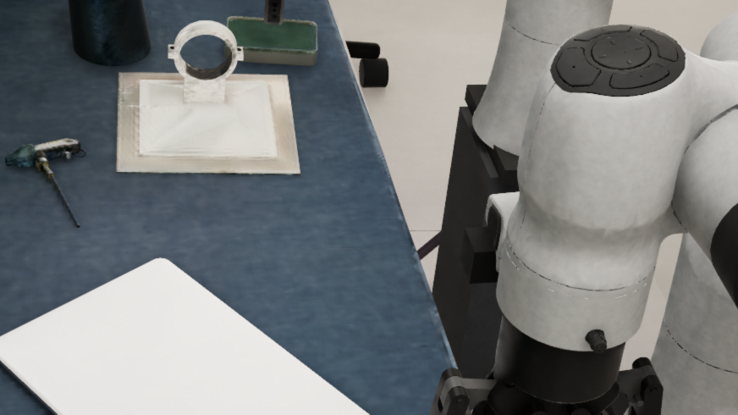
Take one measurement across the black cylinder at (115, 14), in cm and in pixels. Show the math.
True size ≈ 8.6 cm
Edges: (70, 19), (144, 11)
Apparent size = sqrt((144 - 70)^2 + (19 - 11)^2) = 74 px
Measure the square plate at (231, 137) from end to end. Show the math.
True size ≈ 19.4 cm
Edges: (117, 96), (290, 98)
Apparent size = sqrt((290 - 117)^2 + (98 - 96)^2) = 173 px
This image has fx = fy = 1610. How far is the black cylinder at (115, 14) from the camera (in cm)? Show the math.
Depth = focal length * true size / apparent size = 1610 * 8.6 / 74 = 187.1 cm
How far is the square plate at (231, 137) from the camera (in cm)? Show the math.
Depth = focal length * true size / apparent size = 1610 * 19.4 / 173 = 180.5 cm
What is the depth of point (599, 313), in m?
0.909
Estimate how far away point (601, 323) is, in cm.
91.4
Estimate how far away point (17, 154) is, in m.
1.670
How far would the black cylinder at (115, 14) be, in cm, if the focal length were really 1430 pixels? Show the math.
Depth = focal length * true size / apparent size = 1430 * 8.6 / 74 = 166.2 cm
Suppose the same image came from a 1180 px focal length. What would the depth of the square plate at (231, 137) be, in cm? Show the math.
Depth = focal length * true size / apparent size = 1180 * 19.4 / 173 = 132.3 cm
